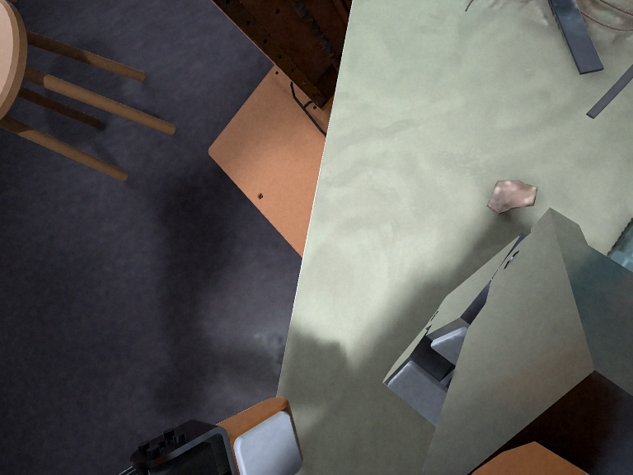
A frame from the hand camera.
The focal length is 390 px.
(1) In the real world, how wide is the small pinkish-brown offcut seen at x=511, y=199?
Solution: about 14mm
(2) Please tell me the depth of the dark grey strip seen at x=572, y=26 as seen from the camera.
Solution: about 189mm
